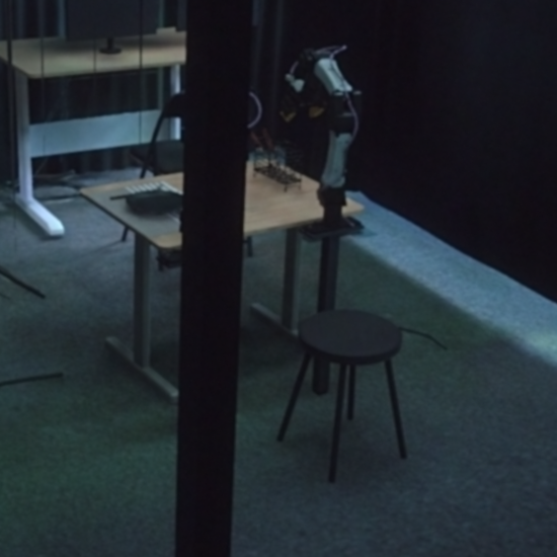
Prompt: What's the camera depth reading for the point at (163, 398)?
Response: 14.1 feet.

Prompt: closest to cam between the black round plate at (161, 196) and the point at (555, 318)?
Response: The black round plate at (161, 196).

Prompt: Quick one: the black wire utensil holder at (271, 169) or the point at (178, 18), which is farther out from the camera?
Response: The point at (178, 18).

